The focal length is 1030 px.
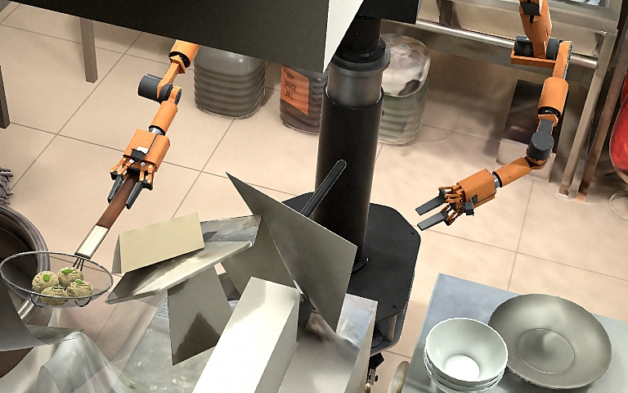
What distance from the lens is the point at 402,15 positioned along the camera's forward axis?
234.9 cm

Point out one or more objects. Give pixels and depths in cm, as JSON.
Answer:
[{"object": "wire mesh strainer", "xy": [11, 270], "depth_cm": 213.0}, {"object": "dish", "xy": [553, 323], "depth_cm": 230.0}, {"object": "white bowl", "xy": [450, 344], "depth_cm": 217.4}, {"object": "long handled ladle", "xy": [336, 169], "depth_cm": 258.0}]

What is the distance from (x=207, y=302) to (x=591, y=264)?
6.060 feet

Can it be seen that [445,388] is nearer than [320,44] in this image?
No

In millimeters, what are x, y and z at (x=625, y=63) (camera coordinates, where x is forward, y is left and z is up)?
(3443, -1045, 446)

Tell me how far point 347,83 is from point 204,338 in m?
0.750

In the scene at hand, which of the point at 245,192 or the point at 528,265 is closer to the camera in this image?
the point at 245,192

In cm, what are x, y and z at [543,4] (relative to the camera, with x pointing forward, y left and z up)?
(236.8, -53.0, 44.3)

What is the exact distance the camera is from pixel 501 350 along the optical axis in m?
2.126

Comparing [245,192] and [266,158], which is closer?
[245,192]

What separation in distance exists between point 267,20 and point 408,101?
2.987 metres

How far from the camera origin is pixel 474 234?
3.681 meters

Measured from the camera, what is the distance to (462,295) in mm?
2367

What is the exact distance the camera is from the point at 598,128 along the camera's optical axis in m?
3.631

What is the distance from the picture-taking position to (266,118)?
13.503 ft

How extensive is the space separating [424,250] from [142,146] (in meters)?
1.457

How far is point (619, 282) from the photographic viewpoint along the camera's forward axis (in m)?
3.547

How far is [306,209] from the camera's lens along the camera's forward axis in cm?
253.0
